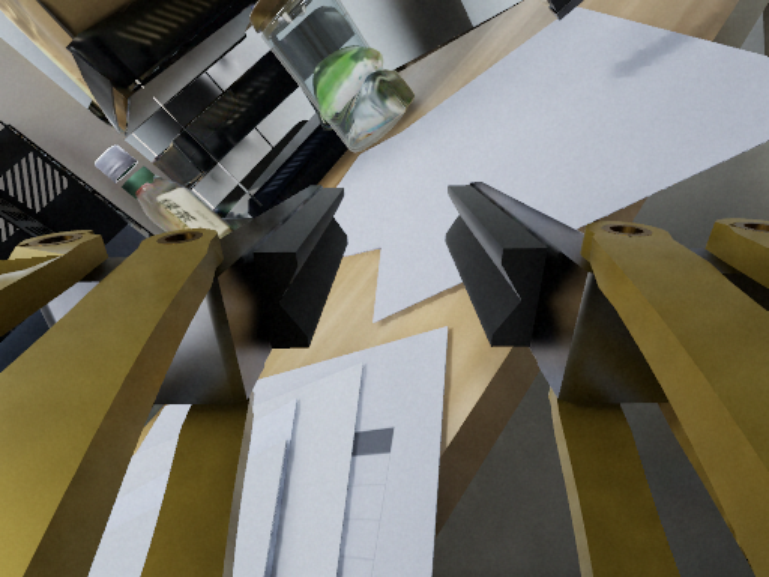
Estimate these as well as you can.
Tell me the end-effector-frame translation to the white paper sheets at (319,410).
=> left: 1.5 inches, down: 4.2 inches, forward: 0.5 inches
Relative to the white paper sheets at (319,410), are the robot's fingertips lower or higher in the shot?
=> higher
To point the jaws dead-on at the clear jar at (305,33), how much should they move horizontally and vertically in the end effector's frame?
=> left: 3.9 inches, up: 4.7 inches
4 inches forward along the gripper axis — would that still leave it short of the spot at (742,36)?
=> yes
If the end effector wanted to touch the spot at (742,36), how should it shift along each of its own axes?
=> right: 7.9 inches, up: 3.0 inches, forward: 5.0 inches
